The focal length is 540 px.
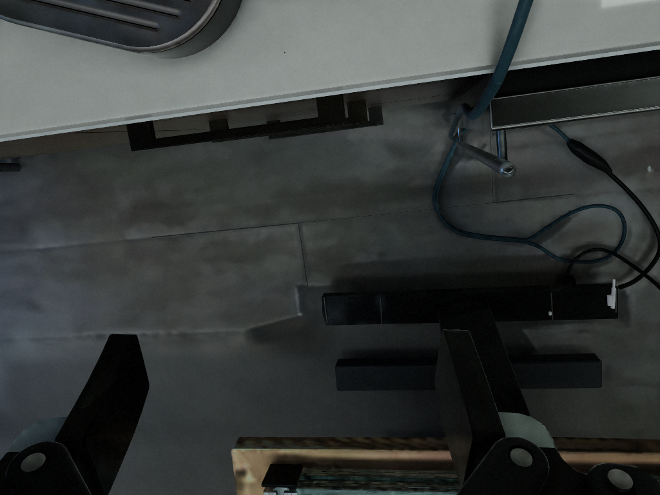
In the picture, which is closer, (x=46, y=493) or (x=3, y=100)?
(x=46, y=493)

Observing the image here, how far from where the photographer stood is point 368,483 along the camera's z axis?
1.833ft

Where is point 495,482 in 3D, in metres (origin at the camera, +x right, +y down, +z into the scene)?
(0.033, 0.047, 0.107)

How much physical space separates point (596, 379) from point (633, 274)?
0.25m

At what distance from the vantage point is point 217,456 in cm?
148.9

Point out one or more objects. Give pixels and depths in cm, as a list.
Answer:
- drip tray [197, 45]: 37.0 cm
- power cord [490, 92]: 37.4 cm

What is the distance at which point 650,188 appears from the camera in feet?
3.80

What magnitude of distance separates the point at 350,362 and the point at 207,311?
397 millimetres

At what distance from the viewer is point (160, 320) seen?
1.42 meters

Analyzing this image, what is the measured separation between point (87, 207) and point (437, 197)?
88.5 centimetres

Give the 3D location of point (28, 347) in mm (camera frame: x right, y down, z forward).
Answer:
(-850, 282, 1512)

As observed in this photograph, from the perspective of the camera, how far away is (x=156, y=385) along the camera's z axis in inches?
57.92

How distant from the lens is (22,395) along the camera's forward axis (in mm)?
1552

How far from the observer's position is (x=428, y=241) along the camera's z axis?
49.70 inches

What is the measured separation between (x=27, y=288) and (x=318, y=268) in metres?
0.81

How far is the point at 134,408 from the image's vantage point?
0.15 m

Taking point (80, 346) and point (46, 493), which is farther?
point (80, 346)

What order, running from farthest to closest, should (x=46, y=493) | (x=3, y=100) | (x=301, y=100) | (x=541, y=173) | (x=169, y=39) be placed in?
(x=541, y=173) → (x=301, y=100) → (x=3, y=100) → (x=169, y=39) → (x=46, y=493)
